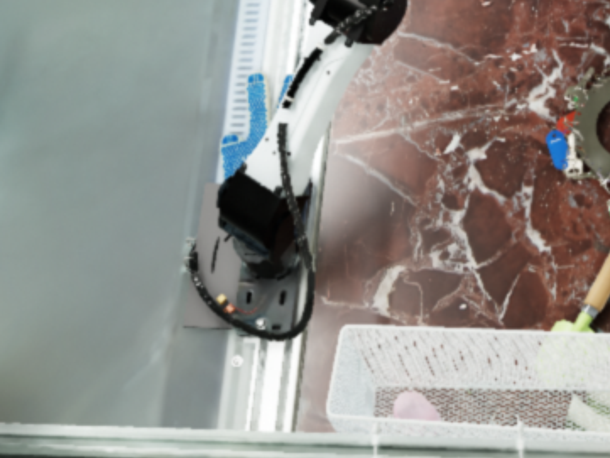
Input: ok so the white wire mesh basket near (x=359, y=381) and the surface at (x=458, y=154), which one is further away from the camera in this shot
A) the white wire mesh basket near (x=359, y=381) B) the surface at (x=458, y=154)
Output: B
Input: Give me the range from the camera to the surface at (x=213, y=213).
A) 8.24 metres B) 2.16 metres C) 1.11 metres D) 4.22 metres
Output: B
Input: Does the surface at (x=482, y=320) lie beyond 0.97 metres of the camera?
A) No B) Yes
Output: B
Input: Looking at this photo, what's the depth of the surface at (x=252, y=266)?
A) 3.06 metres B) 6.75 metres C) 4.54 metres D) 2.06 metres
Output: D
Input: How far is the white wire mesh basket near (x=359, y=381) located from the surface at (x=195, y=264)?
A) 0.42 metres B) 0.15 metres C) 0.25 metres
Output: A
